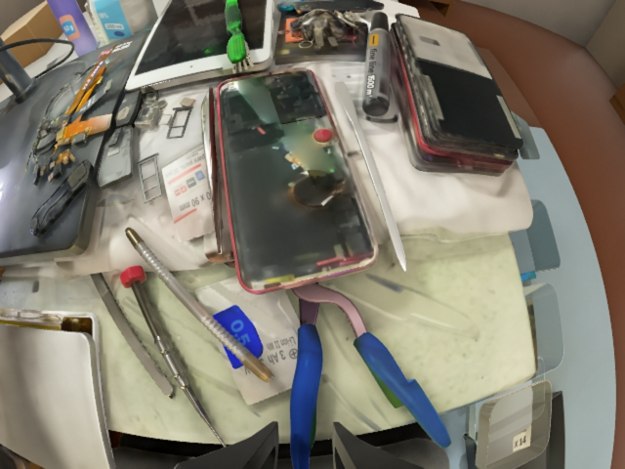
1. Estimate how far from the lens the red framed phone near (308,172) is.
A. 10.8 inches
B. 6.7 inches
B
2. What distance is the white rectangular casing near (36,316) from the camera at?
A. 3.7 inches
B. 5.9 inches
C. 1.5 inches
D. 2.4 inches
B
3. What's the 3D distance point (442,319) to the blue handled pliers near (409,393)?
A. 0.2 inches
B. 1.0 inches
C. 2.0 inches
D. 0.4 inches
C
4. Depth of the blue handled pliers near (409,393) from the viewer?
A. 5.6 inches
B. 25.6 inches
C. 11.9 inches
A
